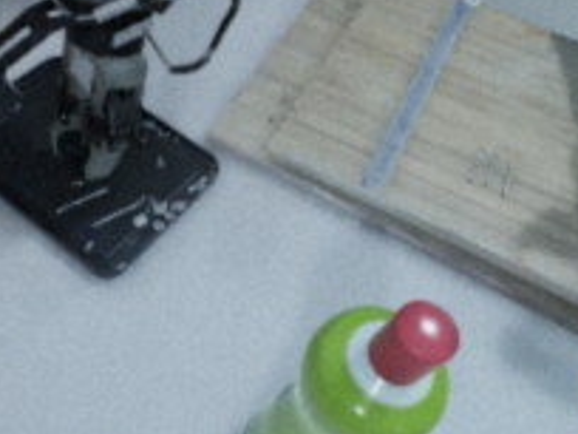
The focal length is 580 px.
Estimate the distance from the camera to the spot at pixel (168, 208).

52.1 centimeters

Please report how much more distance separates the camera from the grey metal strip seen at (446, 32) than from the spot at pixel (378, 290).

18.1 centimeters

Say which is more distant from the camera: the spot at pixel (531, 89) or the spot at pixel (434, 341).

the spot at pixel (531, 89)

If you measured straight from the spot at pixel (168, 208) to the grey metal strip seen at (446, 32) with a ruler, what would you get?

40.6 centimeters

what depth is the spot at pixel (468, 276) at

56.4 centimeters

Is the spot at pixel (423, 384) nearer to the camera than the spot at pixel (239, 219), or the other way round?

the spot at pixel (423, 384)

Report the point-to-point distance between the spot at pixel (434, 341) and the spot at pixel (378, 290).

30.2 centimeters

